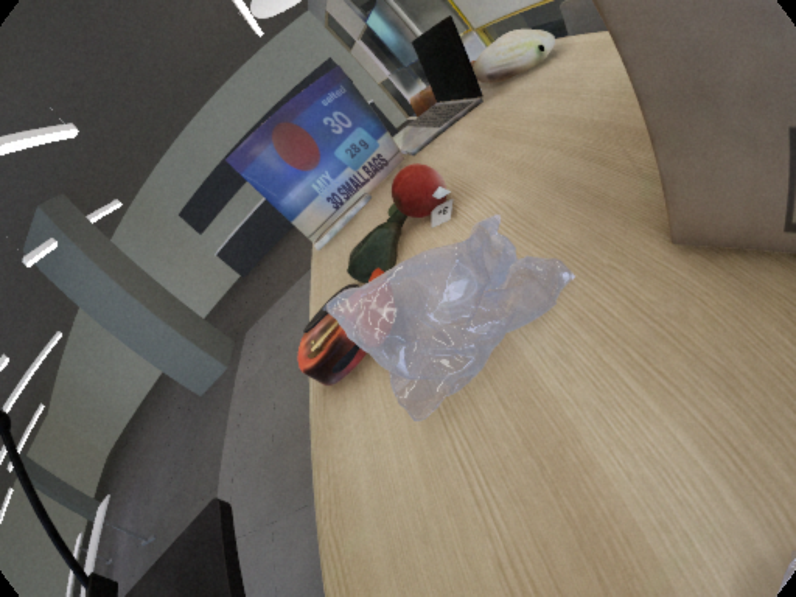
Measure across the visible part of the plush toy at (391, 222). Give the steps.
Physical size ≈ 17.5 cm
Edge pixels: (348, 260), (443, 179)
Size in pixels = √((443 - 348)² + (260 - 179)²) = 125 px
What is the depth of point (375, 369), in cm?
31.1
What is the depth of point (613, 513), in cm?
11.6
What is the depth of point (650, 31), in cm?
8.4
